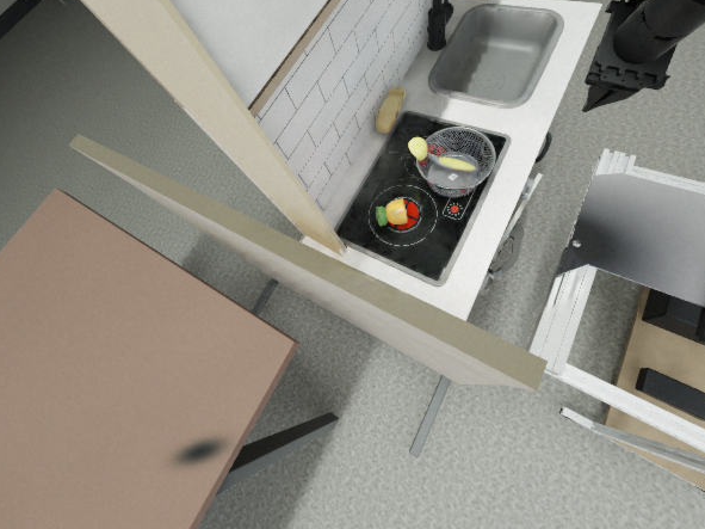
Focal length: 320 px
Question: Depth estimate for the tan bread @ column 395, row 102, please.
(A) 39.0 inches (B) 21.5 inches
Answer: B

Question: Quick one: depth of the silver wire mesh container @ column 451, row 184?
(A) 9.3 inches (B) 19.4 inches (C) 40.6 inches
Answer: B

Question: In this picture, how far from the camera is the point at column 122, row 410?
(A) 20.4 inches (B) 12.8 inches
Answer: A

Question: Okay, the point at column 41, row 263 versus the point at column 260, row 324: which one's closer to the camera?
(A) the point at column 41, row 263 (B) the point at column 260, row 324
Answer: B

